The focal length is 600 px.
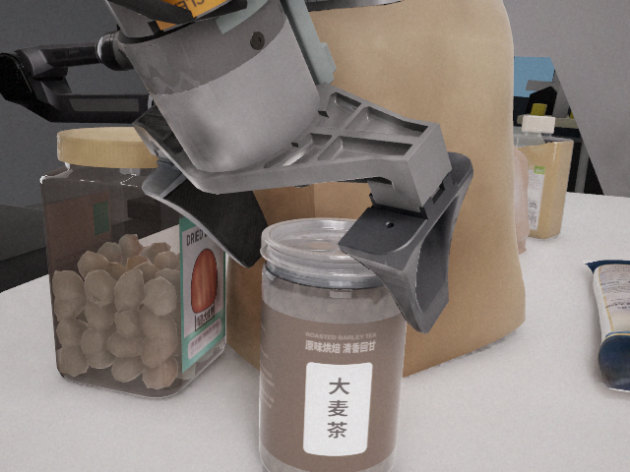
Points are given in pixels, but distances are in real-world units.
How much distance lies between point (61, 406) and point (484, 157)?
29.9 cm

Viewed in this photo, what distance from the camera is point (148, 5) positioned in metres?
0.168

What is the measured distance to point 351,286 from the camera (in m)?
0.257

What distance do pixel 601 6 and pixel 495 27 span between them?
1.059m

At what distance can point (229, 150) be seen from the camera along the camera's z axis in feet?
0.693

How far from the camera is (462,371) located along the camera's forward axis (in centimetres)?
41.4

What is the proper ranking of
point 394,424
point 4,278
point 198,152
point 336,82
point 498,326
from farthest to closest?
point 4,278 → point 498,326 → point 336,82 → point 394,424 → point 198,152

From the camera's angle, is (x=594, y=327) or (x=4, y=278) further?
(x=4, y=278)

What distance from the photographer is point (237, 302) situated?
0.406m

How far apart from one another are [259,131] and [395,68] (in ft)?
0.482

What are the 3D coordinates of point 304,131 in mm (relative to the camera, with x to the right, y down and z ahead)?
(-4, -38, 216)

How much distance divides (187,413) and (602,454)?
0.233 metres

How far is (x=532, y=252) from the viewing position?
722 millimetres

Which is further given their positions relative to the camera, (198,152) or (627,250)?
(627,250)

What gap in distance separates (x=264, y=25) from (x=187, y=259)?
18.6 cm

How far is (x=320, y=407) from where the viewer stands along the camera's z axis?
26.9 cm

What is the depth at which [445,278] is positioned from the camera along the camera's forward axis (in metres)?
0.248

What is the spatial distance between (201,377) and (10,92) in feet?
2.339

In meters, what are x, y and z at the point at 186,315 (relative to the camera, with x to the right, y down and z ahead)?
(-0.077, 0.048, 0.358)

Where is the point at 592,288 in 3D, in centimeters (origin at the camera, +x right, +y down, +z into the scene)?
(27.8, 5.3, 59.8)

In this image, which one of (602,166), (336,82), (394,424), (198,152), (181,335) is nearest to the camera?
(198,152)

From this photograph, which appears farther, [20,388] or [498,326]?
[498,326]

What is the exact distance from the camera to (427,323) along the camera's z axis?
247 millimetres
